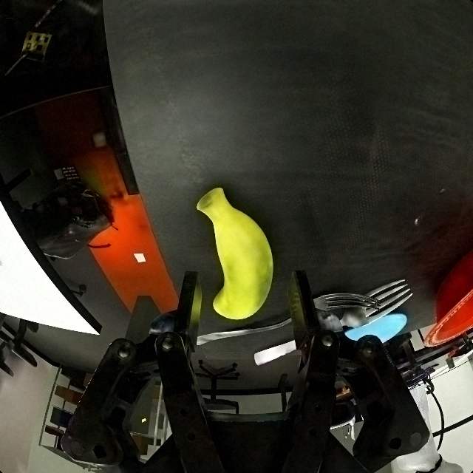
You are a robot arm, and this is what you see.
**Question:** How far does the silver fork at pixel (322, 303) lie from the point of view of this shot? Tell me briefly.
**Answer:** The silver fork at pixel (322, 303) sits about 18.0 centimeters away.

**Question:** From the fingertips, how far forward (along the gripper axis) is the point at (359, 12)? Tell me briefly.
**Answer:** Roughly 1.9 centimeters.

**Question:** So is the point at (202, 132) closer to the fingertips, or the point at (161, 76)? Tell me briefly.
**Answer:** The point at (202, 132) is the closer one.

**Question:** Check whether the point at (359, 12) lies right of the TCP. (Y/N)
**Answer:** Y

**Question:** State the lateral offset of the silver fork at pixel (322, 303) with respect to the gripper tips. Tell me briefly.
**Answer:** Around 6.8 centimeters to the right.

